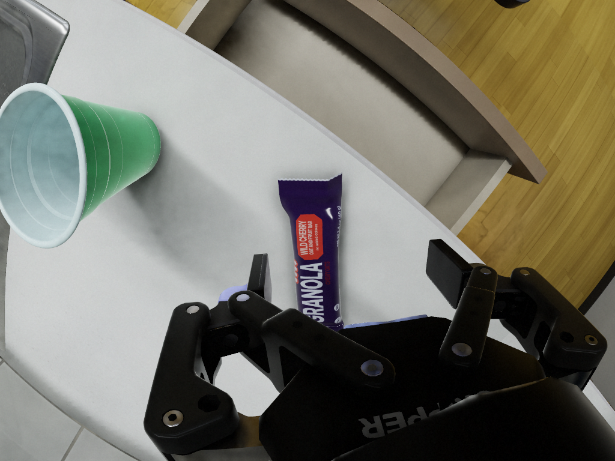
> For this image, determine the depth of the snack bar at 320,292. (in cm)
25.2
> For this image, determine the depth of point 555,252. (in cm)
116.9
> For this image, determine the depth of point 91,231. (in cm)
25.7
> For this image, determine the depth of the green cup at 72,154. (in cm)
18.8
> For this image, determine the depth of point 250,365. (in cm)
30.4
> For this image, determine the depth of point 290,48. (in cm)
34.5
> Tell me the distance from the viewpoint to point 142,334. (in cm)
29.7
